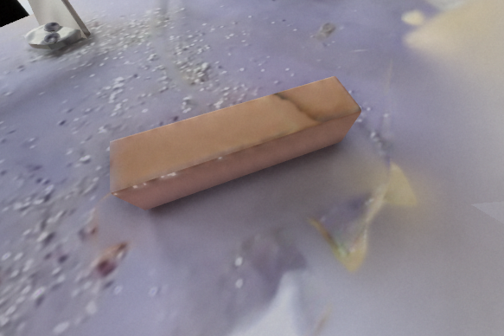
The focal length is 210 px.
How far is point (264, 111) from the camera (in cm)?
6.4
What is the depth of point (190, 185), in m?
0.07
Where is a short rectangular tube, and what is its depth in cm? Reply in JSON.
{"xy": [271, 126], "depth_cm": 6.2}
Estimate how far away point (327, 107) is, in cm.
6.5
